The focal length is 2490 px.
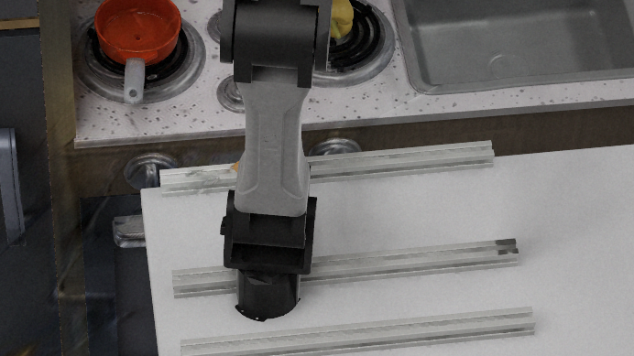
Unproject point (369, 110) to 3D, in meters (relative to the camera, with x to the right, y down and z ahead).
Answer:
(0.054, -0.070, 2.573)

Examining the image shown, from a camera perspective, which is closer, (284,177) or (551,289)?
(284,177)

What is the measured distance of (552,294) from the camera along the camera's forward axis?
2363 millimetres

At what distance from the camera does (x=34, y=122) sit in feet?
8.220

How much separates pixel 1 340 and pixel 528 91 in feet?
2.153

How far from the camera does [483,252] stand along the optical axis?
2.371 meters

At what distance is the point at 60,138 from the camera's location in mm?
2529

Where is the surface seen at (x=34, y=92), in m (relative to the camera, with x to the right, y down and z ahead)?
(-0.281, -0.085, 2.473)

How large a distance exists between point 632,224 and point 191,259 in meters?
0.430

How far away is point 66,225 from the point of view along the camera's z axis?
2634 millimetres

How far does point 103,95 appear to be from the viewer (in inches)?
101.13

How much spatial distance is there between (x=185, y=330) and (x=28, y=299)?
437 mm

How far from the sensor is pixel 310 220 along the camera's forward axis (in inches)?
89.87

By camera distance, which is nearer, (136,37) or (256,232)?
(256,232)

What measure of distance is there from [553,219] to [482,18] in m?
0.393

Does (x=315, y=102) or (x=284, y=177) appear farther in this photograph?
(x=315, y=102)

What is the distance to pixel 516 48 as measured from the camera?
2.732m

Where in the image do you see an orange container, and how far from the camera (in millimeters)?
(138, 28), 2607 millimeters
